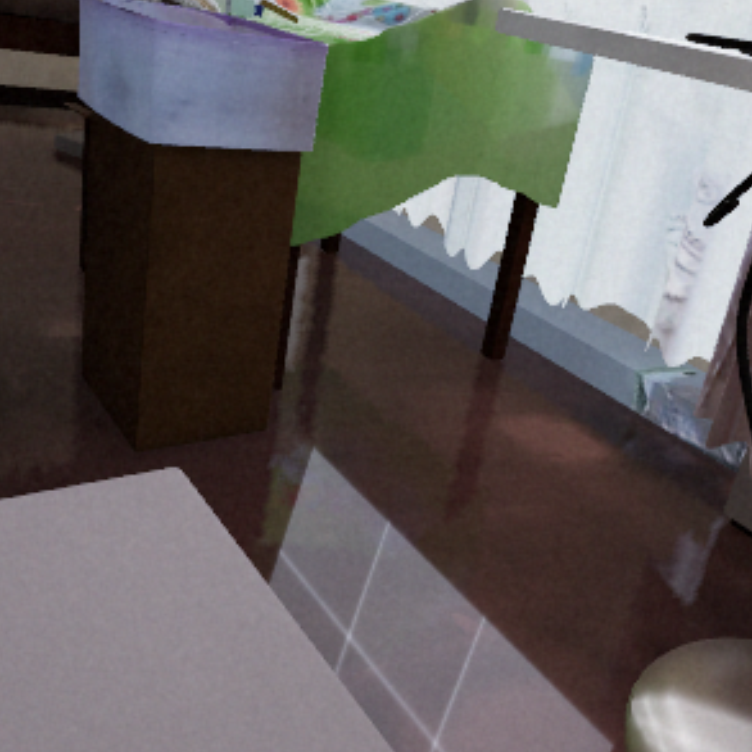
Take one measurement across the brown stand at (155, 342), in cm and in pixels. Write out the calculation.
Physical size ≈ 45.2 cm
Edge pixels: (142, 451), (180, 146)
Size in pixels = √((180 - 142)² + (451 - 146)²) = 307 px
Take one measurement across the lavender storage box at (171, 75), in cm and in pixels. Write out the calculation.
Physical size ≈ 35.0 cm
Edge pixels: (80, 61), (320, 98)
Size in pixels = √((320 - 80)² + (98 - 61)²) = 243 px
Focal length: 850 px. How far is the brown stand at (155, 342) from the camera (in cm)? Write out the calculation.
Depth = focal length × physical size / size in pixels = 850 × 45.2 / 307 = 125.1 cm
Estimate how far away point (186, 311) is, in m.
1.22
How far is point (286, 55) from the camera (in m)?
1.13
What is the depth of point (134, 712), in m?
0.42
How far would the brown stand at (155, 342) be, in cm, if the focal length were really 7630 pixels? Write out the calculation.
Depth = focal length × physical size / size in pixels = 7630 × 45.2 / 307 = 1123.4 cm
